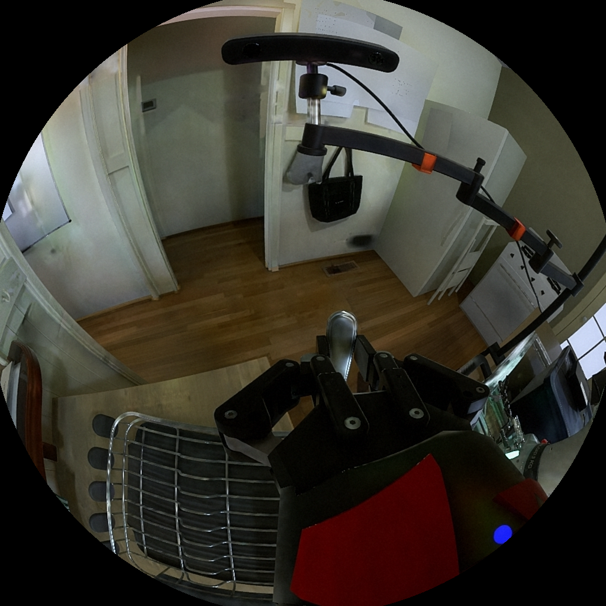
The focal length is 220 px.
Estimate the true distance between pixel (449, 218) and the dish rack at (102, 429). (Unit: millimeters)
1977 millimeters
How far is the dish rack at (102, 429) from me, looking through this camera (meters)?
0.192 meters
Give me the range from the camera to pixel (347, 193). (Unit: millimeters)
1458 millimeters
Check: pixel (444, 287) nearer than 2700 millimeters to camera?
yes
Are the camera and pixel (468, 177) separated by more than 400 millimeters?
no
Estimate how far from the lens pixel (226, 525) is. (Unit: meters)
0.197 meters
